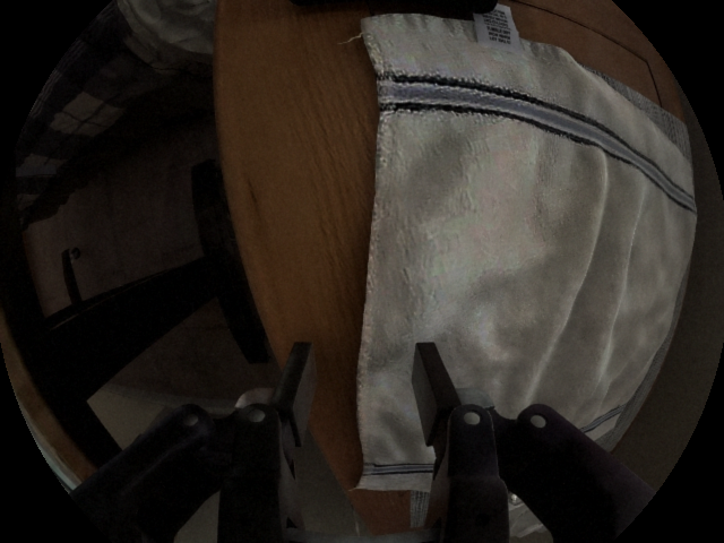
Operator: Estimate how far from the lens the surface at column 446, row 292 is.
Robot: approximately 4 in
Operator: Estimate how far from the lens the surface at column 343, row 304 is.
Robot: approximately 4 in
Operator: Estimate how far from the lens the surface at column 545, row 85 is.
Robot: approximately 3 in
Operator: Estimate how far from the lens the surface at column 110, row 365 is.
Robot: approximately 8 in
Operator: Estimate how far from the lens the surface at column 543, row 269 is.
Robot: approximately 4 in
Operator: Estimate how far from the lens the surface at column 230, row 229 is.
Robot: approximately 29 in
